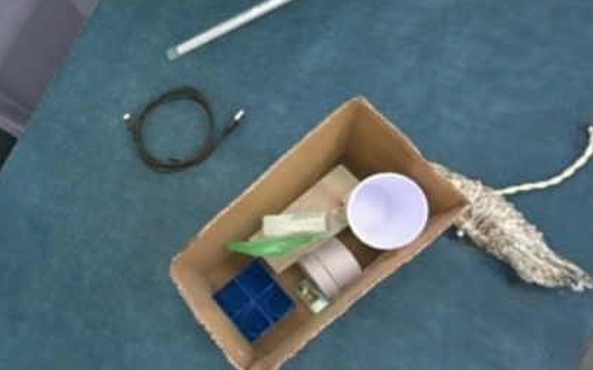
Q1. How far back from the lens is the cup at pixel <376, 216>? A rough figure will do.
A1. About 56 centimetres.

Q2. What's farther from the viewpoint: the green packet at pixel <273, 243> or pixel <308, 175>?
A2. Pixel <308, 175>.

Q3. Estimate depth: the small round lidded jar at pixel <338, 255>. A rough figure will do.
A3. About 53 centimetres.

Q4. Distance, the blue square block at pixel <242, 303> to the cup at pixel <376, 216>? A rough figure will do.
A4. About 18 centimetres.

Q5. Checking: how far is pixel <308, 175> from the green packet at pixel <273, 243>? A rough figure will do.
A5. About 11 centimetres.

